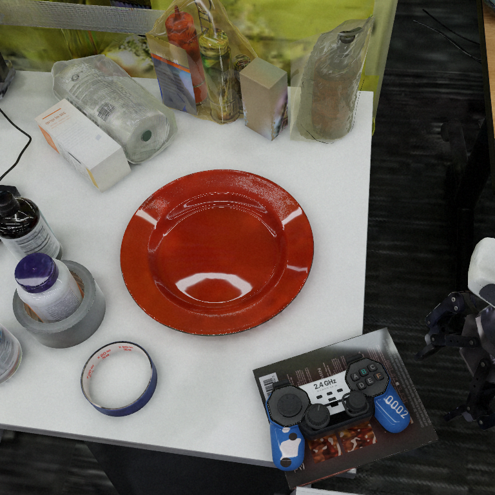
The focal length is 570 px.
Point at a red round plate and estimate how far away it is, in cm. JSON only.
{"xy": [236, 270], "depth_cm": 76.2}
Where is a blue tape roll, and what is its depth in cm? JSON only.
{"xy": [84, 379], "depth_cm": 68.1}
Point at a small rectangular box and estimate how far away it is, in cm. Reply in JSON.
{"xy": [270, 81], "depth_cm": 79.6}
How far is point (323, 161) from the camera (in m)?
0.856
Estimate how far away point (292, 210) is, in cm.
78.6
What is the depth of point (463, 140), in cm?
164.9
